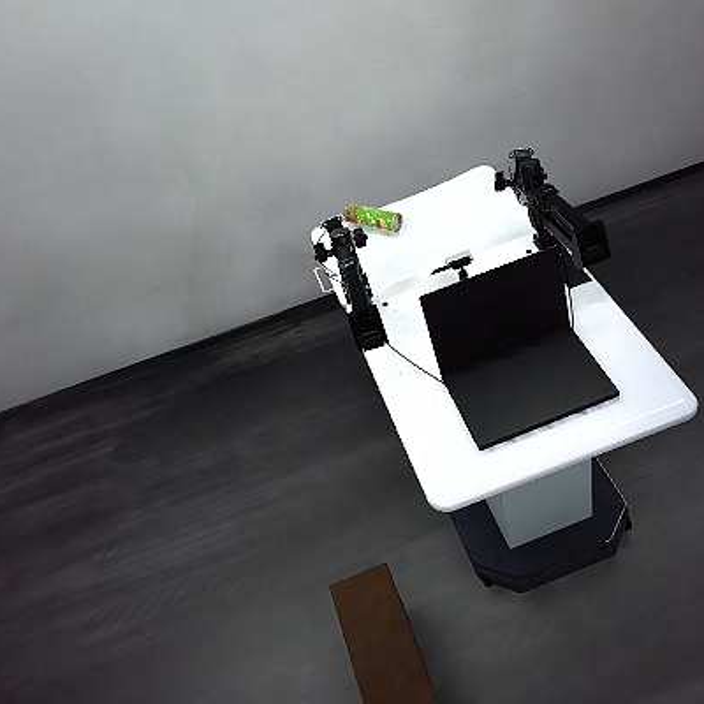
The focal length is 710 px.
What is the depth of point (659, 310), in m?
2.883
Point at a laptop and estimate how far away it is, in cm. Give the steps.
Pixel: (495, 354)
Edge pixels: (485, 271), (546, 425)
Span in the image = √((546 − 485)² + (425 − 271)²) = 166 px
Actual span ≈ 41.0 cm
Distance from the camera = focal length × actual span / span in the image = 710 × 41.0 / 166 = 175.4 cm
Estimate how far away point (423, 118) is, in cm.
278.7
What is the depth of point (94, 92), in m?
2.371
